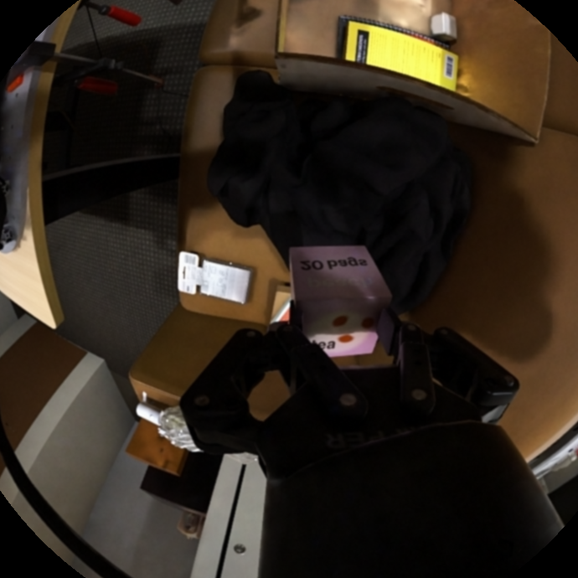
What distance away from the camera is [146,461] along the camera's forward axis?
3.536 feet

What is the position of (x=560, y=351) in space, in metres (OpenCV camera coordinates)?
(0.310, 0.073, 0.153)

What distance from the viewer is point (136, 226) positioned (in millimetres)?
995

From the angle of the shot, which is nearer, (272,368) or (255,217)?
(272,368)

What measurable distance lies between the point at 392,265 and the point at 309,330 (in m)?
0.21

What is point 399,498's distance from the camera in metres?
0.03

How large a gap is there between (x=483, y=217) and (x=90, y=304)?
6.391 feet

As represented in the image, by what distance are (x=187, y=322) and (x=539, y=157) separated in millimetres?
747

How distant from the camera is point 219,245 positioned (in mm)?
515

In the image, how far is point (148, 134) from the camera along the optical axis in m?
0.78

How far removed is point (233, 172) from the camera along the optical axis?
32.1 cm

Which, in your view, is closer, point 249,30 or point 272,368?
point 272,368

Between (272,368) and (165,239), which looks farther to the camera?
(165,239)

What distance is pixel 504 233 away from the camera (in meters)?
0.23

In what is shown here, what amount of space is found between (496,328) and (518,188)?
0.611 ft

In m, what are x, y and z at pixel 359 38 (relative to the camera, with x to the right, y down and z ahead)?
(0.109, -0.399, 0.238)

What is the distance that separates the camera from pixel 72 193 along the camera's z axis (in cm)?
26.8
